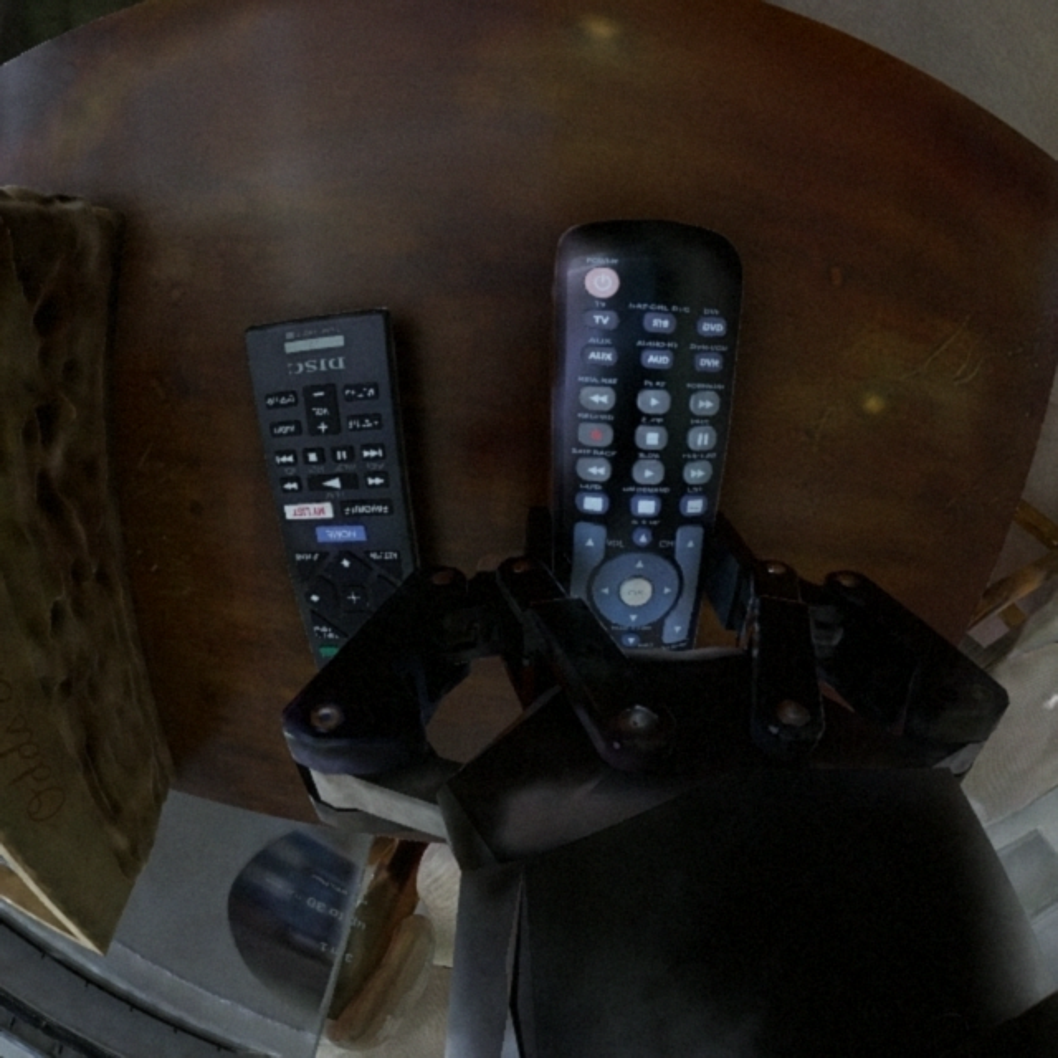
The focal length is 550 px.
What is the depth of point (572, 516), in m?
0.15
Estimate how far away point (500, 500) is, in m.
0.18
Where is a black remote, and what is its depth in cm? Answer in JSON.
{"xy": [683, 288], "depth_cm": 12.1}
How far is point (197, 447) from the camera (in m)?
0.17
